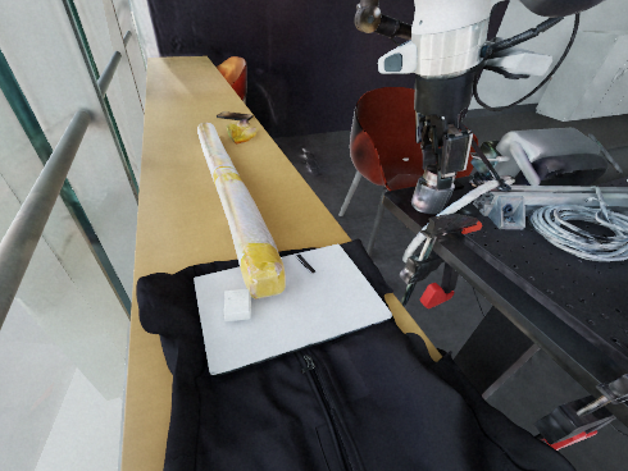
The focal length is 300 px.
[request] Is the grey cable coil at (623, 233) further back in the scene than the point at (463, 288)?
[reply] nope
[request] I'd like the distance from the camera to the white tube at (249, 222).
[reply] From the lens, the white tube at (249, 222) is about 0.572 m away.
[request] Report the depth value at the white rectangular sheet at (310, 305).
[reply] The estimated depth of the white rectangular sheet at (310, 305) from the camera is 0.502 m.
